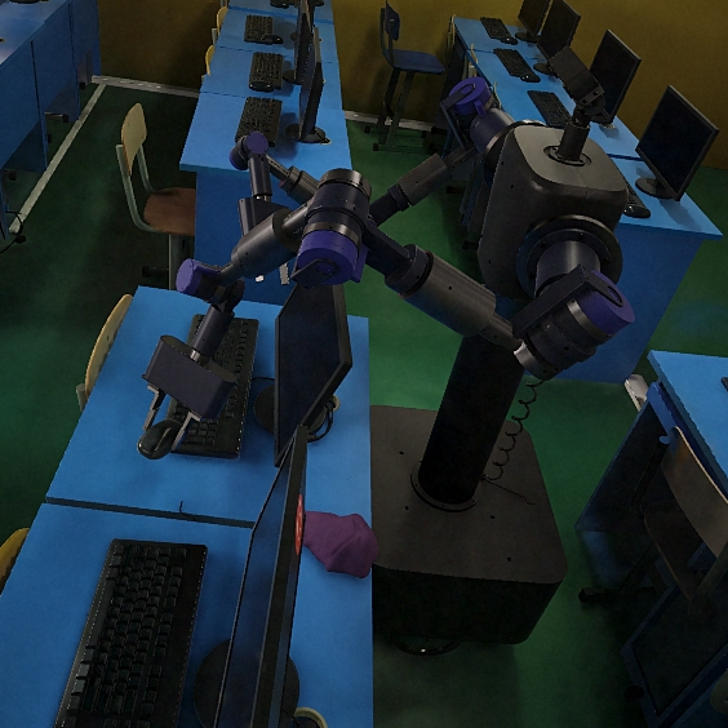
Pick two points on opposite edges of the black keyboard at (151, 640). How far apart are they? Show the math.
Real size ≈ 16.8 cm
Edge pixels: (84, 628), (190, 647)
Size in the image = √((190 − 84)² + (647 − 628)²) = 108 px
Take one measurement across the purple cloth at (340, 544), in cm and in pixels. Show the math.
Real size ≈ 9.7 cm
Edge pixels: (338, 572), (343, 516)
Size in the image = √((343 − 338)² + (572 − 516)²) = 56 px
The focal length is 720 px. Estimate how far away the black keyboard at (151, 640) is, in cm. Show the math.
Depth = focal length × real size / size in the image = 720 × 16.8 / 108 = 112.0 cm
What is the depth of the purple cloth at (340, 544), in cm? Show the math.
Depth = focal length × real size / size in the image = 720 × 9.7 / 56 = 124.7 cm
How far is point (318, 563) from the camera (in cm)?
128.2
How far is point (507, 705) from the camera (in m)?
1.92
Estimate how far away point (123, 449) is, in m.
1.42
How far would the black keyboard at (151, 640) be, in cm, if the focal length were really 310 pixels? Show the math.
Depth = focal length × real size / size in the image = 310 × 16.8 / 108 = 48.2 cm
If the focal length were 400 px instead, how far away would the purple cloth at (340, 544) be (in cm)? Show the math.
Depth = focal length × real size / size in the image = 400 × 9.7 / 56 = 69.3 cm
